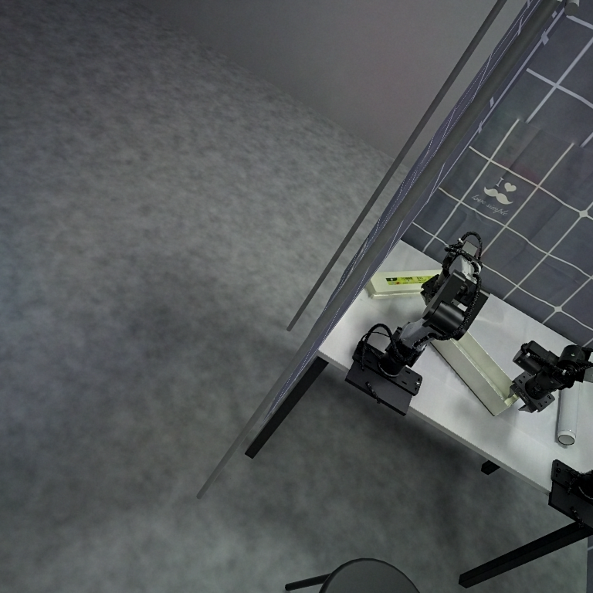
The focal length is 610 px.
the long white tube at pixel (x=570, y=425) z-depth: 1.72 m
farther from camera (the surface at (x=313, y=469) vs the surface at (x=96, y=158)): the surface at (x=96, y=158)
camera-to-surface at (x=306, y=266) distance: 2.85 m
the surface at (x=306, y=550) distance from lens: 2.05 m
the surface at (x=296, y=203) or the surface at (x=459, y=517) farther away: the surface at (x=296, y=203)
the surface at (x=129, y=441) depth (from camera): 2.05 m
